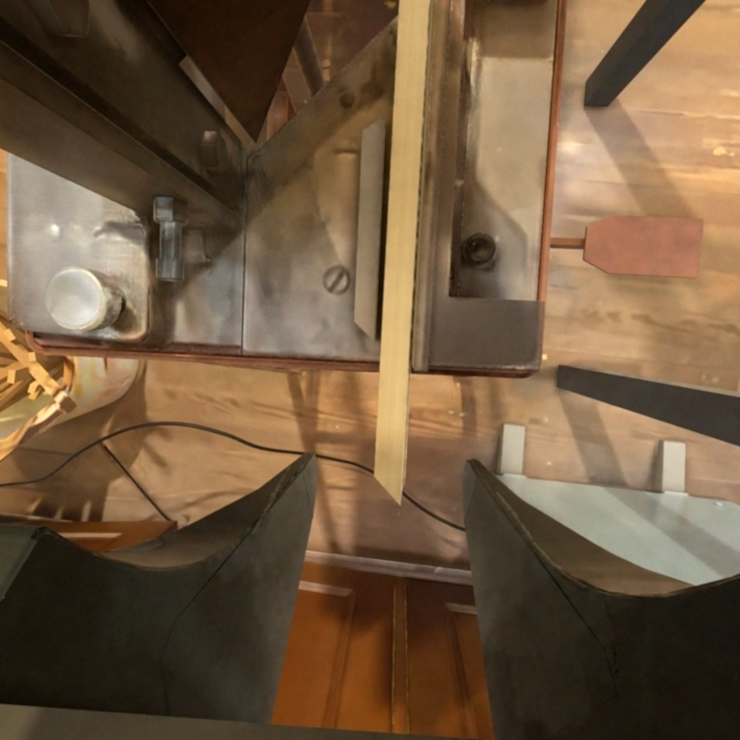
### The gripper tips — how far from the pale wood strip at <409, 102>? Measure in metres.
The fingertips are 0.123 metres from the pale wood strip at <409, 102>.

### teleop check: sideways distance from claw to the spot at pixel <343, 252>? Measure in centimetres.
It comes to 2.4 centimetres left.

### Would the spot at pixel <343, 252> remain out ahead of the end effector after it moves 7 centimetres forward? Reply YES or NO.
YES

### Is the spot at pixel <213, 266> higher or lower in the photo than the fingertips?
In the photo, the spot at pixel <213, 266> appears higher than the fingertips.

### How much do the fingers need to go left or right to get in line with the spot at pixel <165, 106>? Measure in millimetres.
That's 73 millimetres left.

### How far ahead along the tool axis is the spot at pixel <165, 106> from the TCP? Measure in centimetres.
7.5 centimetres from the fingertips.

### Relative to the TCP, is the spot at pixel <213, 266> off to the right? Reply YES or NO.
NO

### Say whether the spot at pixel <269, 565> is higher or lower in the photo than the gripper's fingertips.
In the photo, the spot at pixel <269, 565> appears lower than the gripper's fingertips.

